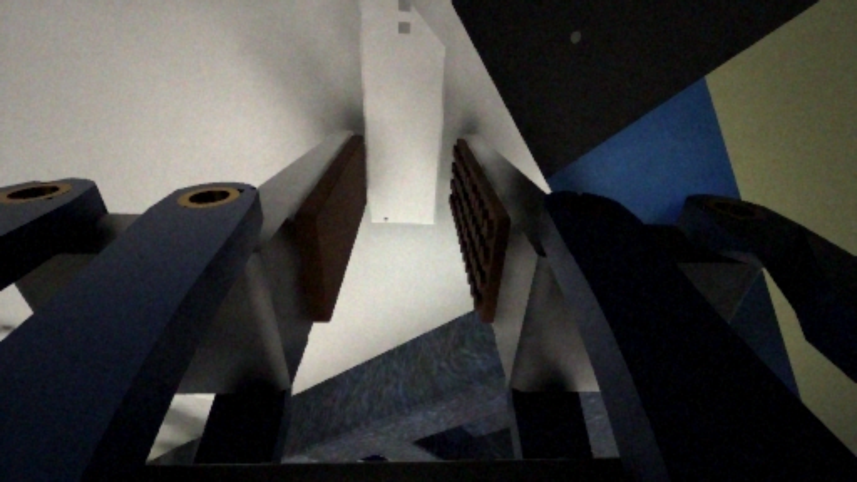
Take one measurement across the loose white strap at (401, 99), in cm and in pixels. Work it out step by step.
Actual span ≈ 5.6 cm
Opposite edges: (401, 12), (401, 222)
Span in the image = 222 − 12 = 210 px
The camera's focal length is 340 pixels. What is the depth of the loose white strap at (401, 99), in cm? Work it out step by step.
Distance from the camera = focal length × actual span ÷ span in the image = 340 × 5.6 ÷ 210 = 9.1 cm
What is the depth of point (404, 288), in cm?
13.7
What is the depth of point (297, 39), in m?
0.09
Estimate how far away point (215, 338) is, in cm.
4.2
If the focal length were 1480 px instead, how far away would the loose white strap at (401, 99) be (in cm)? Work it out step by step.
Distance from the camera = focal length × actual span ÷ span in the image = 1480 × 5.6 ÷ 210 = 39.5 cm
